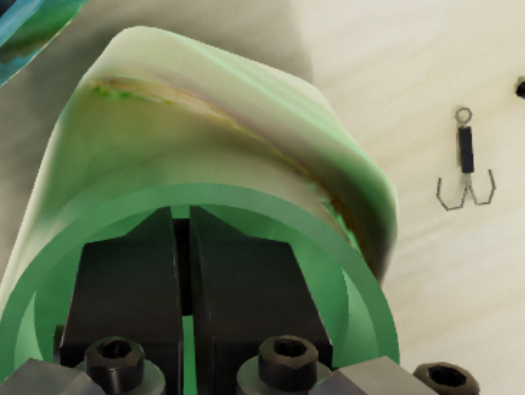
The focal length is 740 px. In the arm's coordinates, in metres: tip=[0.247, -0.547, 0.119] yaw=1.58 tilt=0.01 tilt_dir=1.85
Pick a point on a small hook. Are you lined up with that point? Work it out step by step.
Small hook: at (466, 167)
Where the gripper would land: (171, 150)
Gap right in the picture ≈ 0.077 m
Gap up in the picture ≈ -0.007 m
Picture right, in the arm's axes = (cos(yaw), sin(yaw)) = (cos(1.58), sin(1.58)) = (-0.009, 1.000)
Picture up, in the arm's axes = (-sin(yaw), cos(yaw)) = (-1.000, -0.009)
Move = gap right × picture right + gap up × picture up = 0.077 × (-0.009, 1.000) + (-0.007) × (-1.000, -0.009) = (0.006, 0.077) m
Target = tip + move = (0.247, -0.547) + (0.006, 0.077) = (0.253, -0.470) m
Distance to move = √(0.006² + 0.077²) = 0.077 m
Lined up (within 0.02 m)? 0.077 ≥ 0.02, so no
